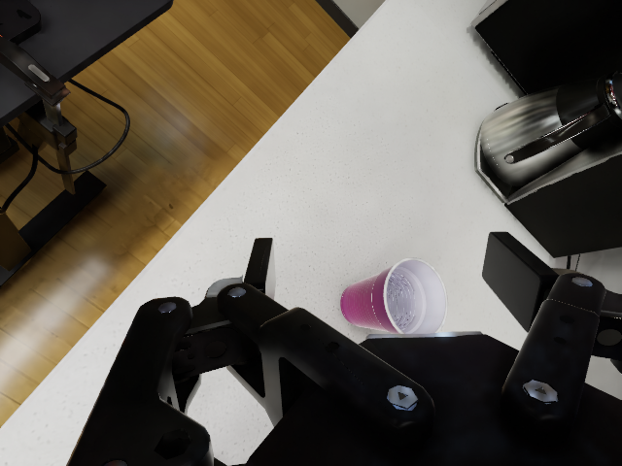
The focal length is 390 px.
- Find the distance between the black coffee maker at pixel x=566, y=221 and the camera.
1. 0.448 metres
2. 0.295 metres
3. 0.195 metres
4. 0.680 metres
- 4
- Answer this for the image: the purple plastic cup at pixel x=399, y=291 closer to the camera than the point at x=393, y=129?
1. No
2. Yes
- 2
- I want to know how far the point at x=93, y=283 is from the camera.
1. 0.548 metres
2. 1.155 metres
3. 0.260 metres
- 2
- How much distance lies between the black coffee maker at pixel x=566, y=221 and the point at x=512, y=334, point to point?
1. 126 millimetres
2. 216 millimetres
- 2
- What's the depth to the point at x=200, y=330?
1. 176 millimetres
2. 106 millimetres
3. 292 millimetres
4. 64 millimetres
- 2
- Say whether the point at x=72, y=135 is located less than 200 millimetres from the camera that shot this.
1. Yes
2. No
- 2
